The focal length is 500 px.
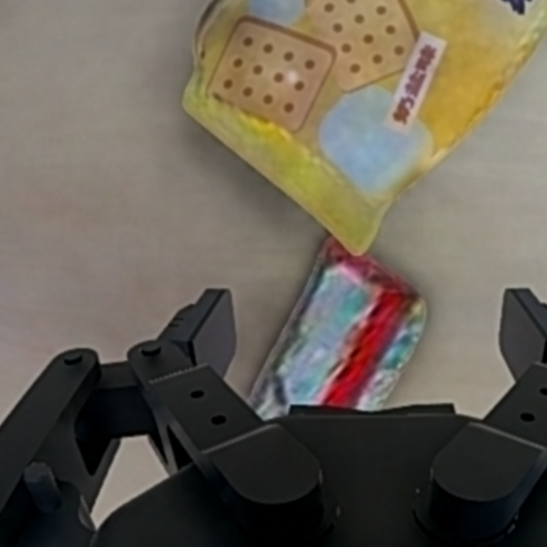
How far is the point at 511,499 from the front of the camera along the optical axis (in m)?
0.05

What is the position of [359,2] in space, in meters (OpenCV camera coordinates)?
(0.023, -0.083, 0.135)

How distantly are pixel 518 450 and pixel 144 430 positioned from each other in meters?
0.08

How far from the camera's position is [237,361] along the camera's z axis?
24.3 cm

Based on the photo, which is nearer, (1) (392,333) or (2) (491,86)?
(2) (491,86)

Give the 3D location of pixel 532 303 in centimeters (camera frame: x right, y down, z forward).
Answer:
(7.0, 0.9, 12.2)

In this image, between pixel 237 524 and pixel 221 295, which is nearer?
pixel 237 524

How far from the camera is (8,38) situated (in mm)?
227

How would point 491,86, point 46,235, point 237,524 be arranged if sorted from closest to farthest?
point 237,524
point 491,86
point 46,235

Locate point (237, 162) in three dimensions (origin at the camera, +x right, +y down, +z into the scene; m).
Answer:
(-0.017, -0.049, 0.218)

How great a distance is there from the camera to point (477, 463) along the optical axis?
5.8 cm

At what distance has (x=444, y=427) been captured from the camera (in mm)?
79

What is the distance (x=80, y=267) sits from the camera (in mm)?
249

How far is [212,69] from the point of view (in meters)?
0.15

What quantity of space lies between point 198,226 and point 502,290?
0.14 metres

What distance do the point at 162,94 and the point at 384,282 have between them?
132 mm

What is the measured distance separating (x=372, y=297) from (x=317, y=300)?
0.02m

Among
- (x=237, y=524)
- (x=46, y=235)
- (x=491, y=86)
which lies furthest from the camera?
(x=46, y=235)

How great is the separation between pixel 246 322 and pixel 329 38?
13.8cm

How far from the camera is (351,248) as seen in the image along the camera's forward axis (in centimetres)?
16.5

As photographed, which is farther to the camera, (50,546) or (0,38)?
(0,38)

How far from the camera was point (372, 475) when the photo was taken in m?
0.07

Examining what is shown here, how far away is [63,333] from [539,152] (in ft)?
0.85
